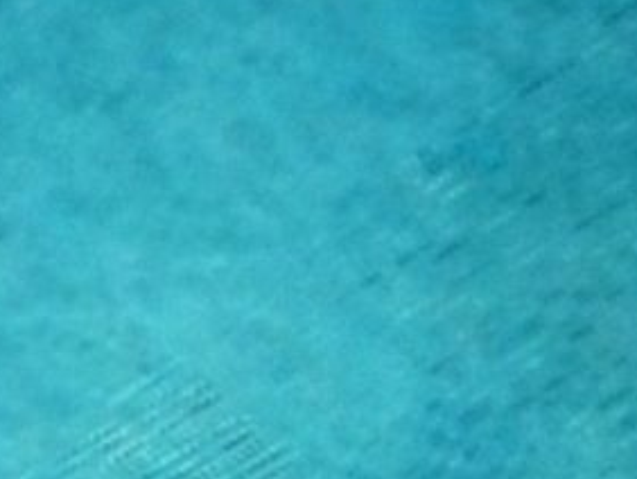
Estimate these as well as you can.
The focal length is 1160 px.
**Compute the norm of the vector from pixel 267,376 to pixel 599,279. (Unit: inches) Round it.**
2in.

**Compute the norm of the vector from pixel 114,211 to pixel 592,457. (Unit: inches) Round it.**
4in.

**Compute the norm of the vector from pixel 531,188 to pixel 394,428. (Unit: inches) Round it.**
2in.

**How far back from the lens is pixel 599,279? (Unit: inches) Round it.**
8in.

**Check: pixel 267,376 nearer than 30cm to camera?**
Yep.

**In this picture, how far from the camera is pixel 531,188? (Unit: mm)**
199mm.

